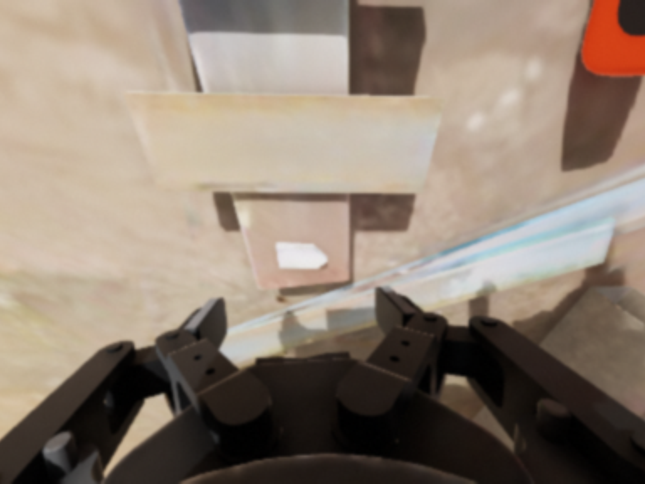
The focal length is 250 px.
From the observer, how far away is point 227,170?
139 mm

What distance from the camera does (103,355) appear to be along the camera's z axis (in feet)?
0.266

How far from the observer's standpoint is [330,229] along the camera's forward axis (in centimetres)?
17.7

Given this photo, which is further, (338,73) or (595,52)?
(595,52)

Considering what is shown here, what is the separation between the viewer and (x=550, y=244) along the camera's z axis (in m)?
0.243

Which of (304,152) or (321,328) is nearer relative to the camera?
(304,152)

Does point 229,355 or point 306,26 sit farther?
point 229,355

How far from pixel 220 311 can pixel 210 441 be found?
8.4cm

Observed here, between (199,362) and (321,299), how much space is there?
0.197m

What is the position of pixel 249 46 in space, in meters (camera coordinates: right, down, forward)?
(-0.036, -0.093, 0.117)

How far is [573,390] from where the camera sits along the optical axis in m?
0.067

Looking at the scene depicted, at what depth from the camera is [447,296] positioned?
0.879 feet

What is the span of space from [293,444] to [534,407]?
0.062 meters

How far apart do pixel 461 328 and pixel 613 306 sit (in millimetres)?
282

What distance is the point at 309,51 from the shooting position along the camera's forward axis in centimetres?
12.2

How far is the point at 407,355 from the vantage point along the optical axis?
0.072 meters

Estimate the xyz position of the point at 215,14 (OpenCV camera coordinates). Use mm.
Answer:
(-49, -103, 109)

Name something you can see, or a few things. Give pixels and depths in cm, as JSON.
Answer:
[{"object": "flat bar", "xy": [439, 281], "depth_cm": 25.5}]
